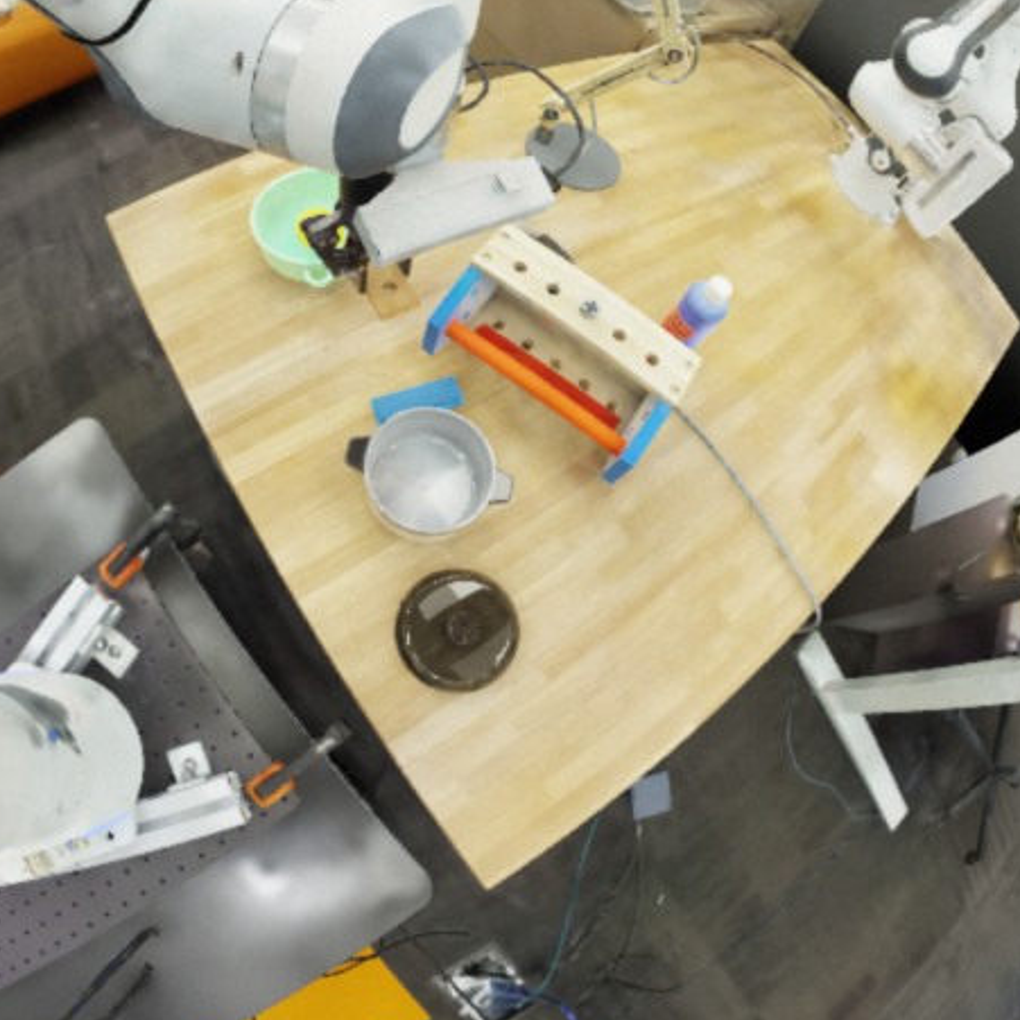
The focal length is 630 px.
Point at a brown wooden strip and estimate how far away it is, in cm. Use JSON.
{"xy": [390, 308], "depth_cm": 54.2}
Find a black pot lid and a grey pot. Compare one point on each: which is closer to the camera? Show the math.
Black pot lid: at (462, 643), depth: about 55.7 cm
Grey pot: at (437, 471), depth: about 64.4 cm
Compare the depths: 55.7 < 64.4
Closer: black pot lid
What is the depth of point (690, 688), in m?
0.602
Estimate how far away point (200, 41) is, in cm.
22.9
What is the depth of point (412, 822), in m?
1.184
